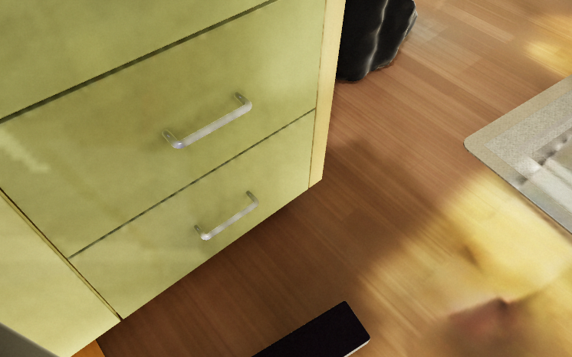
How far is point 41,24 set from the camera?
310 mm

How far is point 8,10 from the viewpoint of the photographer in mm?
290

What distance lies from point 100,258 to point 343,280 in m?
0.47

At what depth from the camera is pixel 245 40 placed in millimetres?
460

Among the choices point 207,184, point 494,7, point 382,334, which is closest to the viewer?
point 207,184

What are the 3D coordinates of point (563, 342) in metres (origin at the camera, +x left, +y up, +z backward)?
(-0.502, -0.297, -0.751)

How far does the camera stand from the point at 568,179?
0.97 meters

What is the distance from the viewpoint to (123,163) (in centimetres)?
45.3

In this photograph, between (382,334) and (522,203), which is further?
(522,203)

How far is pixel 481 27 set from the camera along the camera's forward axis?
4.428 feet

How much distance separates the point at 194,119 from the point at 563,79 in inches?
45.81

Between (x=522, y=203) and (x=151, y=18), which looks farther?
(x=522, y=203)

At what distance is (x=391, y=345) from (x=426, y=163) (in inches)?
17.67

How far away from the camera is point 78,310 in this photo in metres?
0.57

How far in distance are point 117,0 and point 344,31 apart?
74.4cm

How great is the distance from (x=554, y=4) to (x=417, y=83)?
695 mm

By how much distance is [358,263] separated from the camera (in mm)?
838

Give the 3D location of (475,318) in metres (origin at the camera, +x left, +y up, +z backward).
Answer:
(-0.355, -0.262, -0.775)

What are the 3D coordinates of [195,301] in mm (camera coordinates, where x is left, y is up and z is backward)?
(172, -235, -787)

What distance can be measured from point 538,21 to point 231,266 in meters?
1.30

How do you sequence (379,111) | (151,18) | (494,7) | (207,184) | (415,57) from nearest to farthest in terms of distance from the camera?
(151,18), (207,184), (379,111), (415,57), (494,7)

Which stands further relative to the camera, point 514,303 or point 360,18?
point 360,18

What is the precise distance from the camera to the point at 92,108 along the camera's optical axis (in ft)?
1.26
